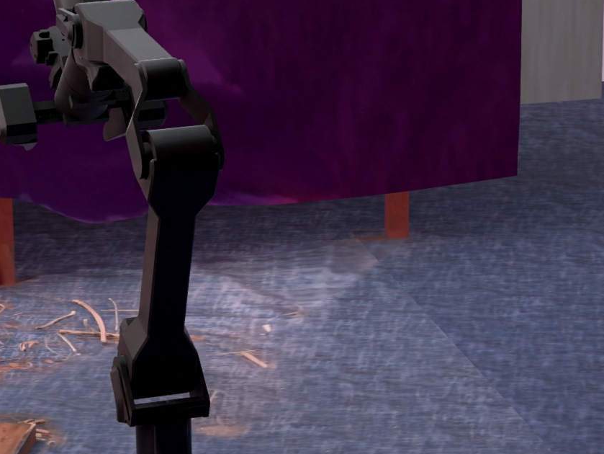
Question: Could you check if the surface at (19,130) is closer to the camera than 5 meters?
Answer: Yes

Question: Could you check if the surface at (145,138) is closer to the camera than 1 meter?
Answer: No

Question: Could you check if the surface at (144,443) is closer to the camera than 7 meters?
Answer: Yes

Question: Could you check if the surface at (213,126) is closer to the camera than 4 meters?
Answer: Yes

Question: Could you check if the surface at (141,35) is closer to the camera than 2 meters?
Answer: No

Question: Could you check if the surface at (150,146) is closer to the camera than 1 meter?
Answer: No

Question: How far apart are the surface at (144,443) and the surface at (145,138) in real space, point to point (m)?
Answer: Approximately 0.34 meters

